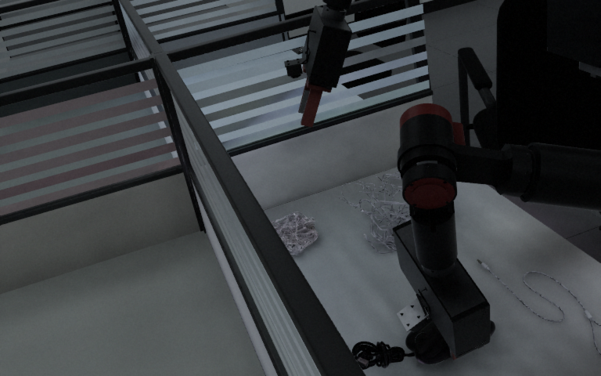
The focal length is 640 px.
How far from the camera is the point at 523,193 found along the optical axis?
64.4 centimetres

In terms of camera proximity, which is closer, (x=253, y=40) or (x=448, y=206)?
(x=448, y=206)

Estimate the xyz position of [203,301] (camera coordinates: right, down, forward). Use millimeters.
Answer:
(-158, 185, 1042)

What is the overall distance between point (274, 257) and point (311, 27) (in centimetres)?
63.4

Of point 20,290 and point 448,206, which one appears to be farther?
point 20,290

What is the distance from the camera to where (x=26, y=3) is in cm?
193.4

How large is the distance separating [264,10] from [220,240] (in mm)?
1419

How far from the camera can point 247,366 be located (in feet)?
2.930

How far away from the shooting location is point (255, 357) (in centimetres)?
90.5

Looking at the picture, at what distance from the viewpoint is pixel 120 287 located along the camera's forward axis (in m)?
1.119

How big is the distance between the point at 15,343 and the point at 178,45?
132.0 centimetres

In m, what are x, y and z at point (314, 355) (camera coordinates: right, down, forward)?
(0.009, 0.102, 0.392)

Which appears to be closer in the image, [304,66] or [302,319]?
[302,319]

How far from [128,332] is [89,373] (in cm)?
9.0

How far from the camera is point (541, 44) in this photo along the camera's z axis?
1.449 meters

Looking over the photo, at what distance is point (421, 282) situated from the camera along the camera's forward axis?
728 mm

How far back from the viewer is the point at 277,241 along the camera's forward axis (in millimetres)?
507
